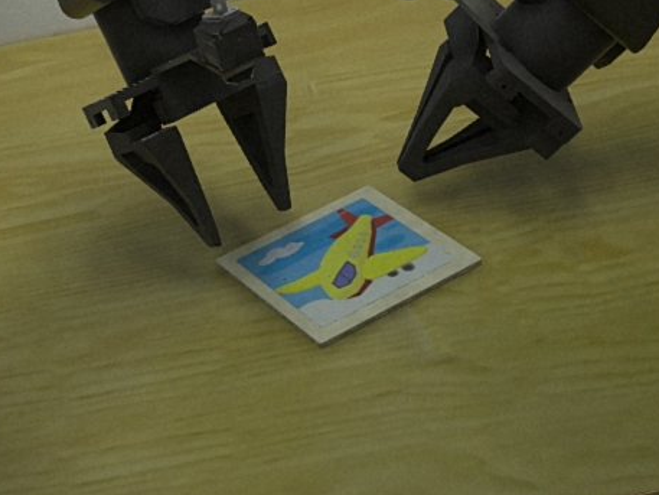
1. Need depth of the airplane puzzle board at [264, 293] from the camera. Give it in centimetres. Tell me briefly.
The camera is 94.1 centimetres from the airplane puzzle board at [264, 293].
2. Q: distance between the airplane puzzle board at [264, 293] and point [15, 452], in centimetres? Tell me briefly.
They're about 16.6 centimetres apart.
3. How far away does point [15, 452] sit from the point where this was shot, in centimetres? Tell me briefly.
Around 86.3 centimetres.
4. Which is the more distant of point [548, 181] and point [462, 450]? Tell me briefly.
Point [548, 181], by depth.
5. Is point [33, 204] nearer than 60 centimetres to the camera or not?
nope
6. What is the depth value of point [609, 137], in centimetres? Tell me briefly.
About 103.5 centimetres.
